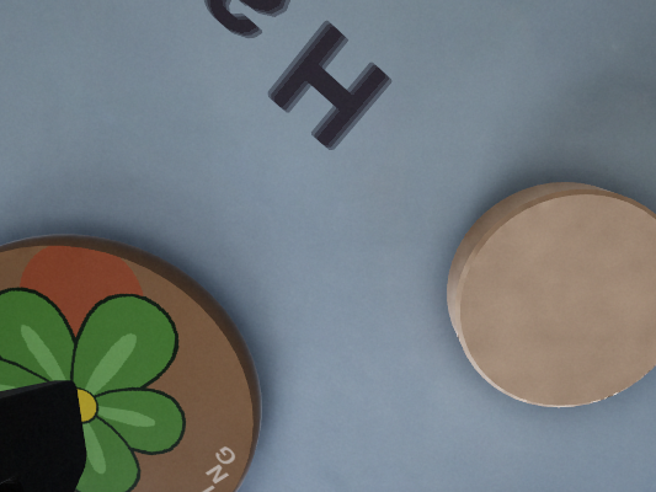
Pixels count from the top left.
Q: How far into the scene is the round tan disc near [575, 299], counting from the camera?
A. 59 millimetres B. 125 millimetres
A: B
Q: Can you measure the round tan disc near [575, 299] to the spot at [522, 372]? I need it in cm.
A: 2.2 centimetres
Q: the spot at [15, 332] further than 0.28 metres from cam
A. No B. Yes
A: A
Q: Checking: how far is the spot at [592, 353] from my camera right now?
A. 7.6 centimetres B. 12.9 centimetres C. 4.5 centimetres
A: B
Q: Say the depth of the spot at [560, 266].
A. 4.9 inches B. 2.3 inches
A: A
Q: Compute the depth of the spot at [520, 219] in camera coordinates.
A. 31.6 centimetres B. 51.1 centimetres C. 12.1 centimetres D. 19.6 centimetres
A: C
